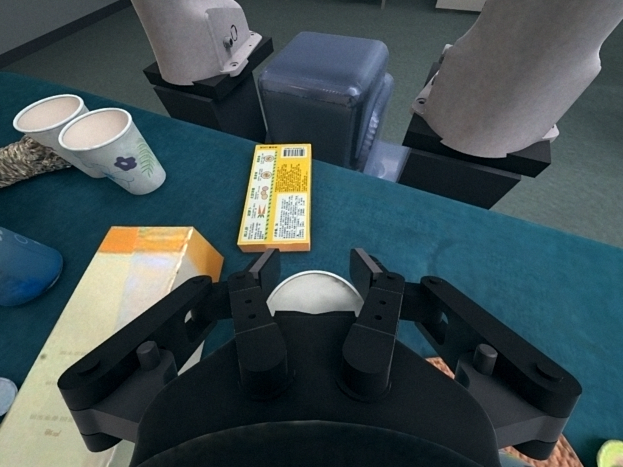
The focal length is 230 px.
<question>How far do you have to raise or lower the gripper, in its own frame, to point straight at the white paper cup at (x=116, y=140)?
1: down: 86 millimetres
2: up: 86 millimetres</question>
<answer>2</answer>
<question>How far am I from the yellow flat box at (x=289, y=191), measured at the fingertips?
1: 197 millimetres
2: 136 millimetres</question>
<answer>2</answer>
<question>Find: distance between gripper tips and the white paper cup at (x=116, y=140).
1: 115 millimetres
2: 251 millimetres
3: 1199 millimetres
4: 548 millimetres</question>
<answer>2</answer>
